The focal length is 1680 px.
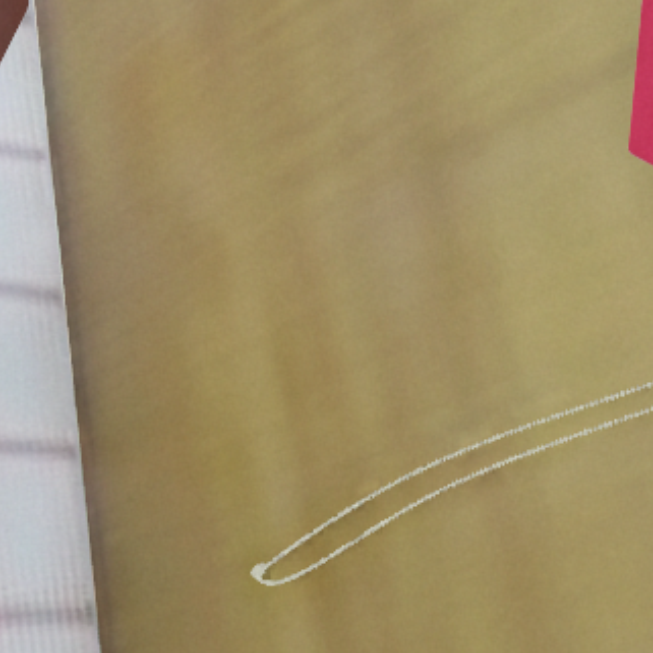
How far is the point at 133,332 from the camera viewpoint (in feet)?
1.350

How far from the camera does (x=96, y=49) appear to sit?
43.5 centimetres

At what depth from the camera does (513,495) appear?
31.6 centimetres

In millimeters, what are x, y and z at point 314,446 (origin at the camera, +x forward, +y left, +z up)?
(359, 3, -25)

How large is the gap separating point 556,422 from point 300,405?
7.2 cm

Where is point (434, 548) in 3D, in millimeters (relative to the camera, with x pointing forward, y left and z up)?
(330, -21, -43)

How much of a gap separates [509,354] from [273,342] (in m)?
0.070

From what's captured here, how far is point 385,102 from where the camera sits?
35.1cm

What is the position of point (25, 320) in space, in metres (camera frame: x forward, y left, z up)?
(0.428, 0.076, 0.002)

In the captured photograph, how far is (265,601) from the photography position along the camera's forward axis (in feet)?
1.203

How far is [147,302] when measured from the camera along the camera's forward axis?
1.340ft

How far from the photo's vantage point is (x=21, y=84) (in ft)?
1.482

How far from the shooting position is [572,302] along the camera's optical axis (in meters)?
0.309

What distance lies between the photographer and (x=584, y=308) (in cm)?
30.7

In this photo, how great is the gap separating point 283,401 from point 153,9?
113 mm
